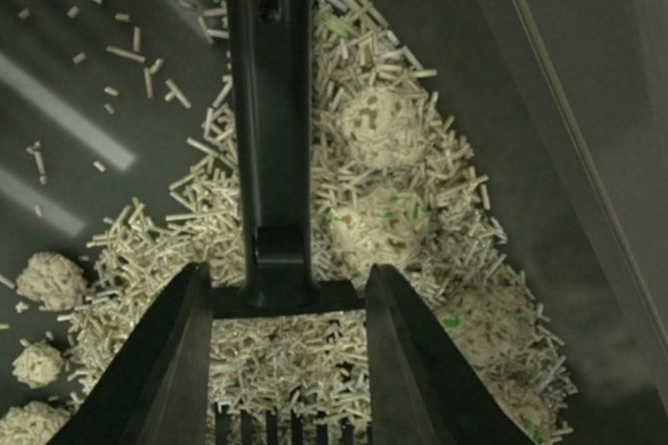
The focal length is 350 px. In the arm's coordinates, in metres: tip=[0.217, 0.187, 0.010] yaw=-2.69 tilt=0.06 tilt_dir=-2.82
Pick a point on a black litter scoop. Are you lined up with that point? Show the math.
Black litter scoop: pixel (271, 52)
Going straight down, the gripper lands at: (283, 274)
Gap right in the image ≈ -0.002 m
Gap up in the image ≈ 0.054 m
Image right, in the arm's axes = (cos(yaw), sin(yaw)) = (cos(-2.69), sin(-2.69)) = (-0.900, -0.436)
Image up, in the arm's axes = (-sin(yaw), cos(yaw)) = (0.436, -0.900)
Move = gap right × image right + gap up × image up = -0.002 × (-0.900, -0.436) + 0.054 × (0.436, -0.900) = (0.025, -0.048) m
New position = tip + move = (0.217, 0.187) + (0.025, -0.048) = (0.242, 0.139) m
Length of the move = √(0.025² + (-0.048)²) = 0.054 m
Lined up (within 0.02 m)? 0.054 ≥ 0.02, so no
